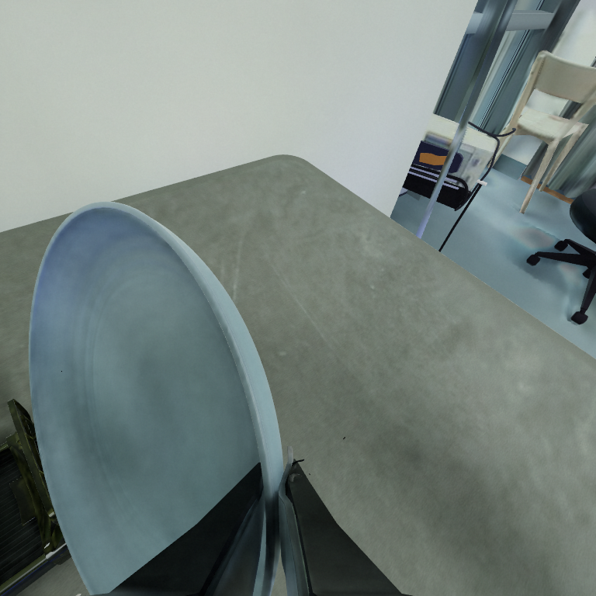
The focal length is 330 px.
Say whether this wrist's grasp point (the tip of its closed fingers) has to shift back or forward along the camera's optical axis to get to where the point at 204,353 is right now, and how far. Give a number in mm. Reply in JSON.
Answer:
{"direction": "forward", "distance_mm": 25}

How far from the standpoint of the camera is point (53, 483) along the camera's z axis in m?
0.196

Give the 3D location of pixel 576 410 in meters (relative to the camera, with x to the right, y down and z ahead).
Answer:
(0.345, 0.140, 0.407)

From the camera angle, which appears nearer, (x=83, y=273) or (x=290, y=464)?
(x=290, y=464)

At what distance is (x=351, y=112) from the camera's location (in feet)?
2.679

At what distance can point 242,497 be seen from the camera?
3.34 inches

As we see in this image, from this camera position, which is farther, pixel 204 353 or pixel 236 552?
pixel 204 353

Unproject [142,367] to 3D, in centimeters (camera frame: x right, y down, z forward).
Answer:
(-7.9, 3.5, 16.7)

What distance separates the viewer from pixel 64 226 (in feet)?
0.509

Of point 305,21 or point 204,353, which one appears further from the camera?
point 305,21

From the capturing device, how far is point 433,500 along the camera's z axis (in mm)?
321

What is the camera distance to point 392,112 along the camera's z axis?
3.054 feet

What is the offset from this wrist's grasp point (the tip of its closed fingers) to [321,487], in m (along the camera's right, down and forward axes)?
(0.030, 0.122, 0.205)

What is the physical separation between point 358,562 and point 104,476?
0.196 metres

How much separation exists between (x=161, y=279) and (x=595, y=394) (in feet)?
1.781

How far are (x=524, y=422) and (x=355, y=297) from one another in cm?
25.3

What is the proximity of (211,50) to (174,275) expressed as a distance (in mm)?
536

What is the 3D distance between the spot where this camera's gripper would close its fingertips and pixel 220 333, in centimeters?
5.5

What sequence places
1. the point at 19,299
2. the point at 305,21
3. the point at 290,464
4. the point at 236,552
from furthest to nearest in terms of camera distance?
1. the point at 305,21
2. the point at 19,299
3. the point at 290,464
4. the point at 236,552

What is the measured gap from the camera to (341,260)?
1.749 feet

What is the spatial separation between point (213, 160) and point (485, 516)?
0.676m

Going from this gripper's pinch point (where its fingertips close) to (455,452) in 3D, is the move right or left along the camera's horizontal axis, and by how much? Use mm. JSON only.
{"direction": "right", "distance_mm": 177}

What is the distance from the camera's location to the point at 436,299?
1.648 feet

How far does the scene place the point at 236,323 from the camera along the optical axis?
0.099 m

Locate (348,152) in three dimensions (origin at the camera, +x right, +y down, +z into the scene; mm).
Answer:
(139, -403, 912)

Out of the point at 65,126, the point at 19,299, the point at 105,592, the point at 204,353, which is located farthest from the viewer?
the point at 65,126

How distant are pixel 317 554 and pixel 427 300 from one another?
1.568ft
